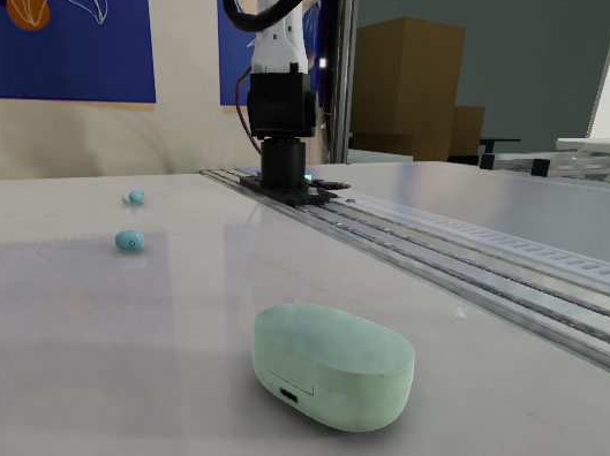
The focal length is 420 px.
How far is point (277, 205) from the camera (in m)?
0.509
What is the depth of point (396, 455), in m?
0.127
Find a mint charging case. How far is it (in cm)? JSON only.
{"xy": [351, 395], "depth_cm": 12.4}
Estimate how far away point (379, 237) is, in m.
0.367
